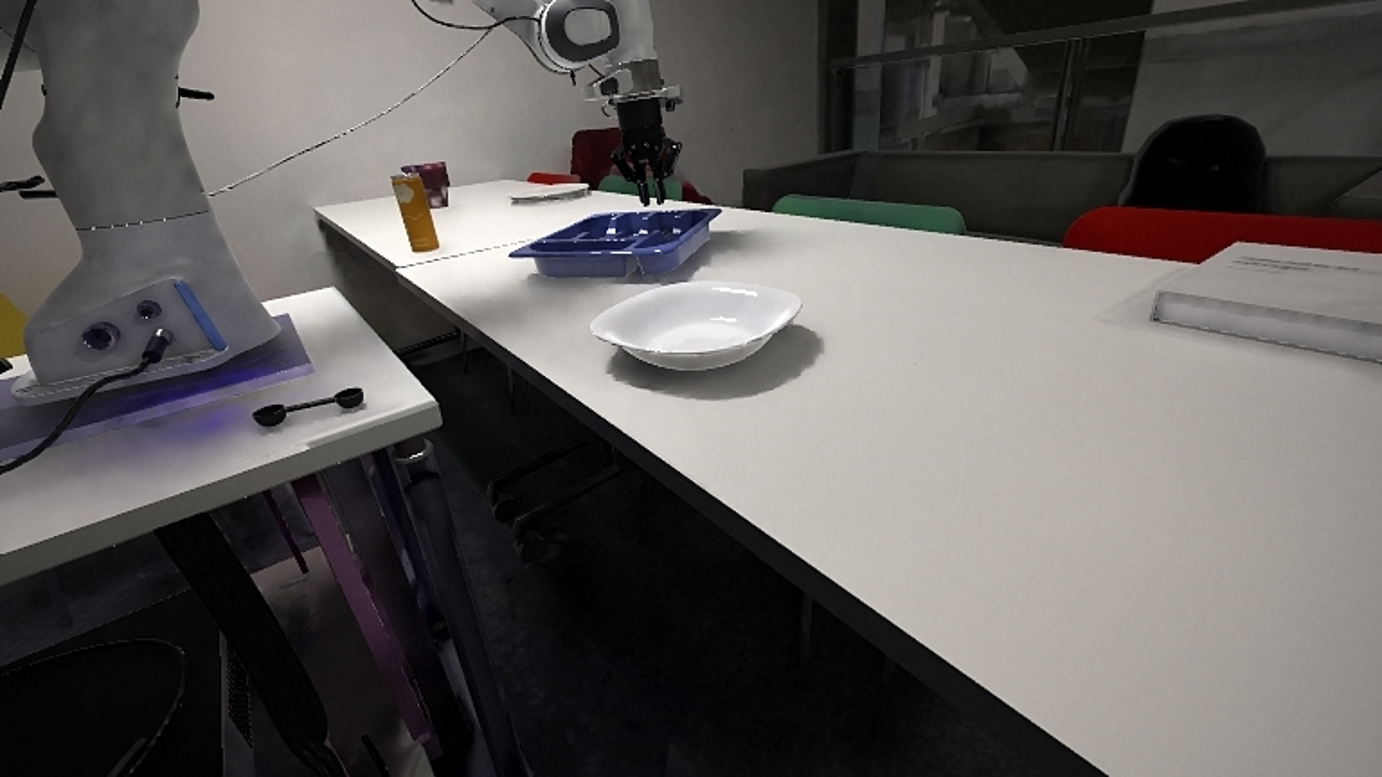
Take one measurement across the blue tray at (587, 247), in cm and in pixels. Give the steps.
Physical size: about 32.4 cm
Opposite edges: (518, 249), (705, 241)
Size in pixels = sqrt((705 - 518)^2 + (249 - 241)^2) = 187 px
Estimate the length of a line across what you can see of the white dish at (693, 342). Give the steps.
Physical size: about 20.6 cm
Opposite edges: (590, 325), (786, 325)
Size in pixels = 786 - 590 = 196 px
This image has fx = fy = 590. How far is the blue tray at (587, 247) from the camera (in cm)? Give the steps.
Distance from the camera = focal length * physical size / size in pixels = 590 * 32.4 / 187 = 102.2 cm
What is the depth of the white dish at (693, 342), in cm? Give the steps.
Distance from the camera = focal length * physical size / size in pixels = 590 * 20.6 / 196 = 62.0 cm
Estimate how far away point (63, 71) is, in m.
0.494
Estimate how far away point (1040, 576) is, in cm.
31.4
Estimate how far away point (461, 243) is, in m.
1.317
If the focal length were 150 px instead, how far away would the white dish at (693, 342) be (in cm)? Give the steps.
Distance from the camera = focal length * physical size / size in pixels = 150 * 20.6 / 196 = 15.8 cm
